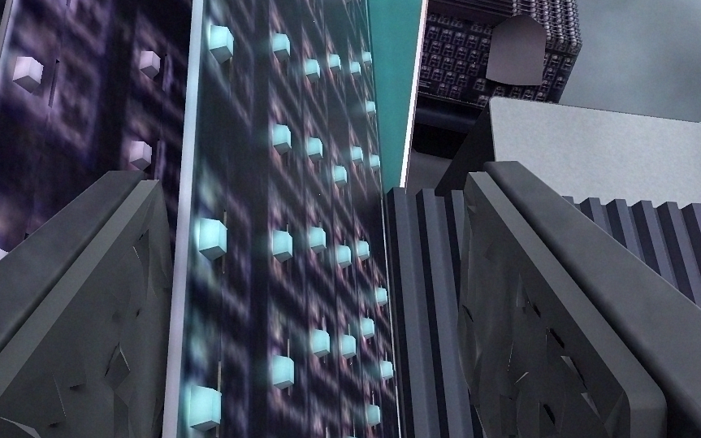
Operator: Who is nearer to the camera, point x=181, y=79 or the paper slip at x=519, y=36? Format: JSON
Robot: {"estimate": "point x=181, y=79"}
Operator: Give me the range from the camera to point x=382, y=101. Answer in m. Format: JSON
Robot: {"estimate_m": 0.26}
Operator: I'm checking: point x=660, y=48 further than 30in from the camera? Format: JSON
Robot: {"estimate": true}
